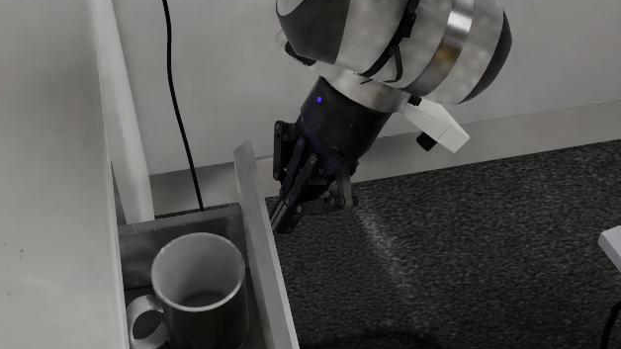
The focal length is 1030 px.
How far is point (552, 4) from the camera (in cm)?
178.9
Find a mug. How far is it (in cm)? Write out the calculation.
Pixel: (195, 289)
Opposite edges: (136, 297), (246, 297)
Size in pixels = 246 − 136 = 110 px
True size ≈ 10.4 cm
Depth = focal length × true size ÷ size in pixels = 1030 × 10.4 ÷ 110 = 97.4 cm
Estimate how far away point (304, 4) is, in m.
0.75
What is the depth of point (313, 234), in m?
1.98
